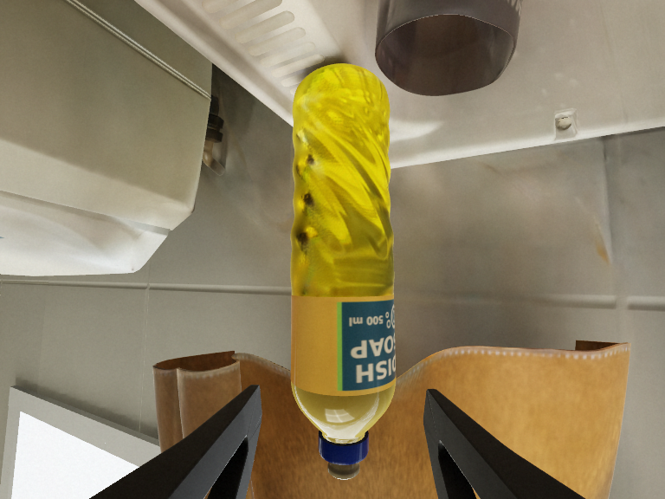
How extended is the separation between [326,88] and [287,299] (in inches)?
9.03

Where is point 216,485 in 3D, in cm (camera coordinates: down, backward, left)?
(6.3, -8.1, 3.1)

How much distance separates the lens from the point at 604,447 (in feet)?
0.532

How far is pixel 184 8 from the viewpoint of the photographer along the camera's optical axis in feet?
0.461

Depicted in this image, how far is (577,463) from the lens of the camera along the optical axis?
0.159m

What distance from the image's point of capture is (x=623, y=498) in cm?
20.4

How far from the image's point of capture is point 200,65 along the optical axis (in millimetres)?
294

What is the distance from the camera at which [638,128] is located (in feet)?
0.705

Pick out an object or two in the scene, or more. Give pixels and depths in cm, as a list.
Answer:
- yellow detergent bottle (332, 96): 16.7 cm

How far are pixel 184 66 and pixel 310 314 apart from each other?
26.3 cm

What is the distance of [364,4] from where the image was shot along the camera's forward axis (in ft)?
0.671

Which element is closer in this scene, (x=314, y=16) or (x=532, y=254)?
(x=314, y=16)

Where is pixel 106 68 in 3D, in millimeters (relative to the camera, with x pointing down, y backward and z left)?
(-130, -218, 162)

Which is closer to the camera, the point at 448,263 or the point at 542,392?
the point at 542,392

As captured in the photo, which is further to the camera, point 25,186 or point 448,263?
point 448,263

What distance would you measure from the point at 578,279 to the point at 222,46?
28.1cm

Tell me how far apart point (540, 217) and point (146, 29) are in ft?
1.144

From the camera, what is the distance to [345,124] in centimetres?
16.7
